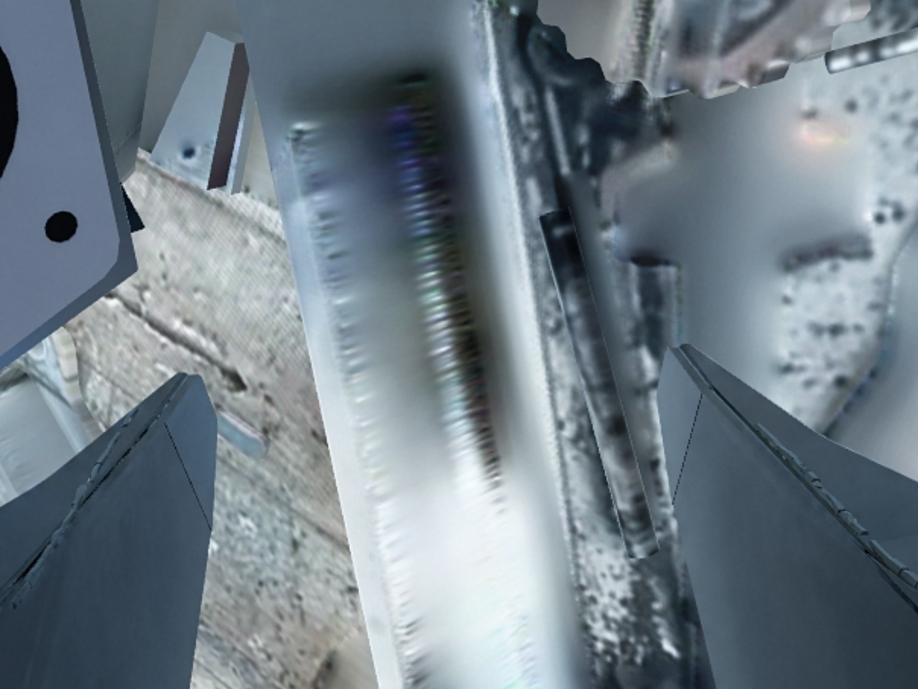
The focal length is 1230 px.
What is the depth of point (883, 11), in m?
0.241
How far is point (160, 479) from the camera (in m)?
0.123
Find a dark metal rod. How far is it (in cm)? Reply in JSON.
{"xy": [590, 353], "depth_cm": 28.8}
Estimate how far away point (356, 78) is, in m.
0.287
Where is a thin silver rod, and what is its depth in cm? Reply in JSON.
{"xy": [838, 60], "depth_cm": 24.3}
